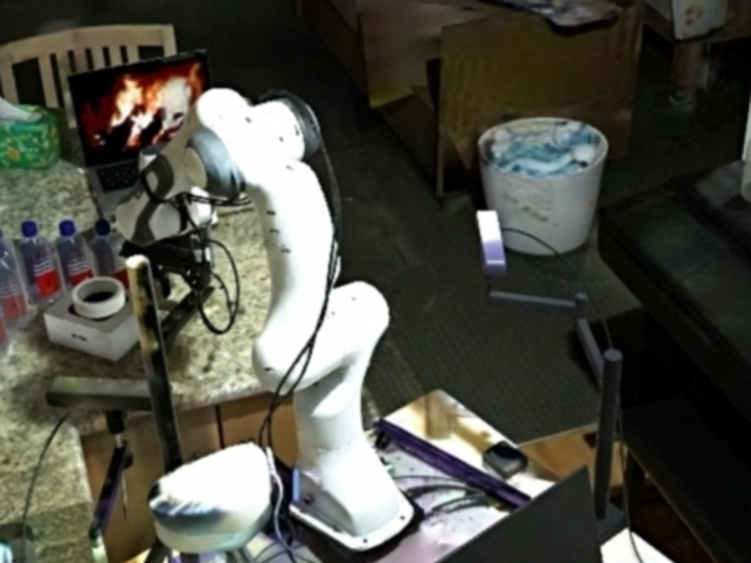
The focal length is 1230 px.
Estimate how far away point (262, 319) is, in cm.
246.5
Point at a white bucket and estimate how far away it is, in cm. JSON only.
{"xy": [523, 159], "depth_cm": 402.8}
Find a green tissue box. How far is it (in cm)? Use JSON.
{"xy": [25, 146], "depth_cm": 273.4}
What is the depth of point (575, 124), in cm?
407.1
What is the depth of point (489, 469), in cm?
224.2
